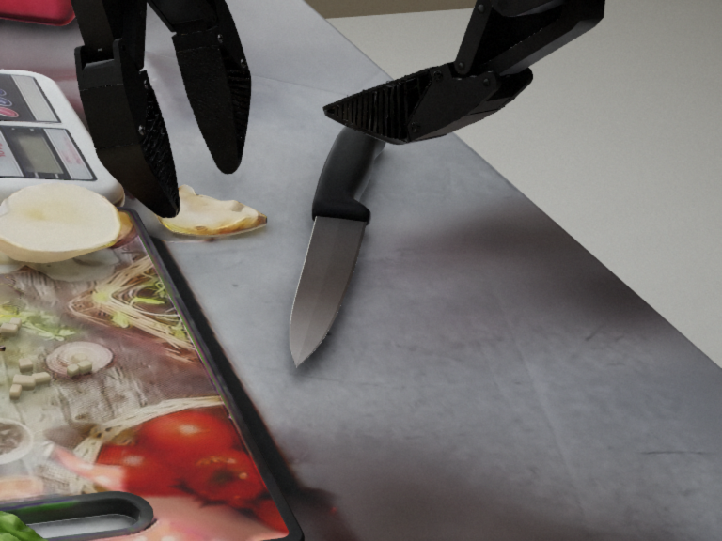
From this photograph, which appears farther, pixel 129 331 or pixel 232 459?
pixel 129 331

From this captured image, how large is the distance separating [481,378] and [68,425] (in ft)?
0.643

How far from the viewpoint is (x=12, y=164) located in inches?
39.70

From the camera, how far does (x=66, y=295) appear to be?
2.994 ft

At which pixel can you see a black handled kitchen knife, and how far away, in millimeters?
(339,264), 962 millimeters

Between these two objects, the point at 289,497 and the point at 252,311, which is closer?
the point at 289,497

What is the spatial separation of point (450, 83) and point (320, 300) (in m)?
0.180

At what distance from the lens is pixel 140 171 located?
95.7 cm

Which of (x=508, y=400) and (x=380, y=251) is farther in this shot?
(x=380, y=251)

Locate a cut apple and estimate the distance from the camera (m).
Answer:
[42,208], 0.939 m

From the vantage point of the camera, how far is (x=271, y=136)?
1129mm

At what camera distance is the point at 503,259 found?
1003mm

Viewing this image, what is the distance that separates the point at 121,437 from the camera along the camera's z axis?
80.4 cm

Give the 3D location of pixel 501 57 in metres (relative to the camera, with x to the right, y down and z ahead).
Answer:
(0.056, -0.085, 0.768)

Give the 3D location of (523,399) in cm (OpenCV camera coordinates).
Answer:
(7.3, 5.9, 87.4)

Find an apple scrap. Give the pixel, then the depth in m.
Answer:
(201,214), 1.016 m

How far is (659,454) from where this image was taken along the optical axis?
0.840 metres

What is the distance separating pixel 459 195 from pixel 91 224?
0.232 metres

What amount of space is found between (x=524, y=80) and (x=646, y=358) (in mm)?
191

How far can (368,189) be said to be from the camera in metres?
1.071
